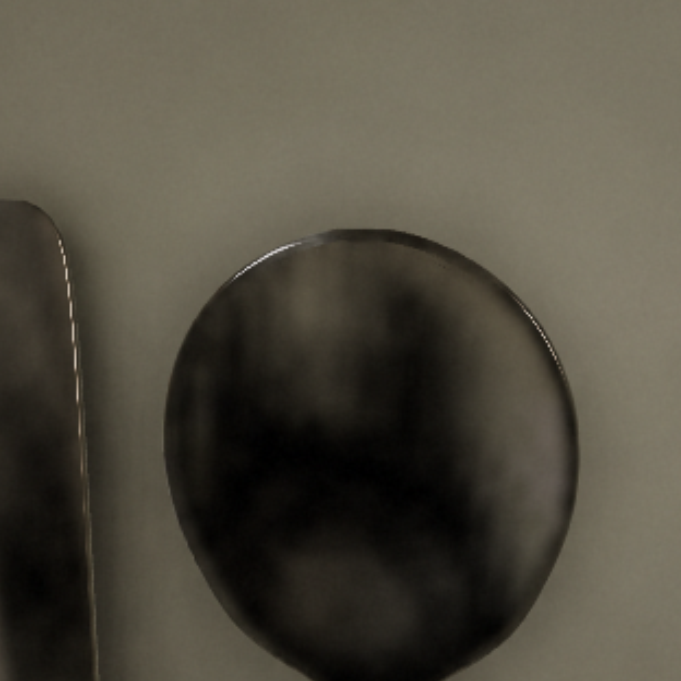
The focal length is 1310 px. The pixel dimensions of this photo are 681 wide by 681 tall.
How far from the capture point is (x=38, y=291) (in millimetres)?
152

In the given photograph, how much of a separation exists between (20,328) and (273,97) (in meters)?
0.039

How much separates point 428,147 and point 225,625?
6.3 cm

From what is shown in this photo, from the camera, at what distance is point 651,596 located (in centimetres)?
15.7

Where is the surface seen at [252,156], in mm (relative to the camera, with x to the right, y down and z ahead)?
(-10, -21, 152)

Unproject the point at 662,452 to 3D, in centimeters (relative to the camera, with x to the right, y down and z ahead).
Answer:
(3.9, 1.3, 15.5)

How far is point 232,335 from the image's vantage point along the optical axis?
116mm

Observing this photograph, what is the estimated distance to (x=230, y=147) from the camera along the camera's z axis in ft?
0.500

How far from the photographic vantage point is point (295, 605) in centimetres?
12.3

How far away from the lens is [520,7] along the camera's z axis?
0.487 feet

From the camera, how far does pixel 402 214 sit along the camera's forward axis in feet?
0.500

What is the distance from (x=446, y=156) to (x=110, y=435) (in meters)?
0.052

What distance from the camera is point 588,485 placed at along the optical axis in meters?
0.156

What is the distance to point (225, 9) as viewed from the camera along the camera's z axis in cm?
15.0

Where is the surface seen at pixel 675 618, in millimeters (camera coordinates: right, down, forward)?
(41, 34, 157)

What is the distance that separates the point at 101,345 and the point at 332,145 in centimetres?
3.6
